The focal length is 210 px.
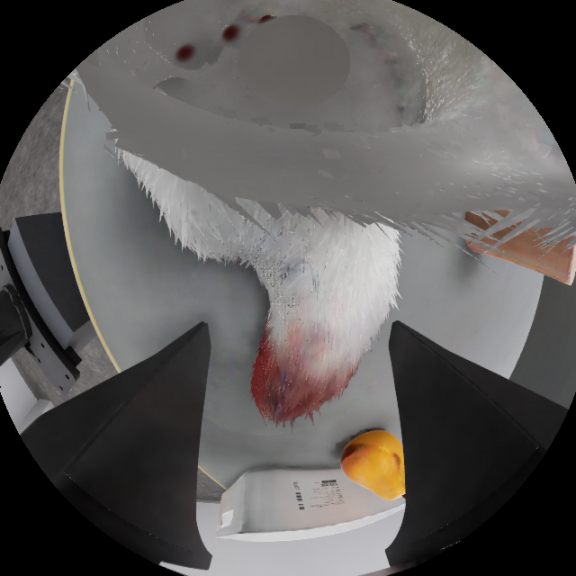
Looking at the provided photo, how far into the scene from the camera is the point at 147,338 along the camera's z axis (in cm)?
12.0

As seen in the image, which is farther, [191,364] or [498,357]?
[498,357]

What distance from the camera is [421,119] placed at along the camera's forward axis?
61mm

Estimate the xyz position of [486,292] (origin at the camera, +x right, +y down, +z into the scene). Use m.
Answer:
(0.204, 0.005, 0.149)

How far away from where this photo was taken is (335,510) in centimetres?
13.5

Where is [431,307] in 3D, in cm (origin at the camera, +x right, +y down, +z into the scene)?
(11.4, 1.5, 14.0)

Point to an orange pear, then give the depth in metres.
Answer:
(368, 463), 0.141 metres

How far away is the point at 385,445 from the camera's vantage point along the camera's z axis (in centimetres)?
15.0

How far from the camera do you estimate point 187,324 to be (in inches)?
4.72

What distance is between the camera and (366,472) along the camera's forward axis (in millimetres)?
138

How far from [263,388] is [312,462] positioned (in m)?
0.204

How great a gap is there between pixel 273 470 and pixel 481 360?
30.3 centimetres

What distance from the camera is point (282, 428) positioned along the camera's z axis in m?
0.163

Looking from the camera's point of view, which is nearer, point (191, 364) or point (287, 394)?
point (191, 364)

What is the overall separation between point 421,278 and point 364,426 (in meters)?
0.162

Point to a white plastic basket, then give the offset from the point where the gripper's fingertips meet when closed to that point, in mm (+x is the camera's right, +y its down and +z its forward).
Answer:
(301, 508), offset (9, 213, 55)

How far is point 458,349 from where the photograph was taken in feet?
0.545

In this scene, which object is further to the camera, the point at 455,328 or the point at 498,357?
the point at 498,357

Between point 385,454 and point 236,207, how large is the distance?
0.230 meters
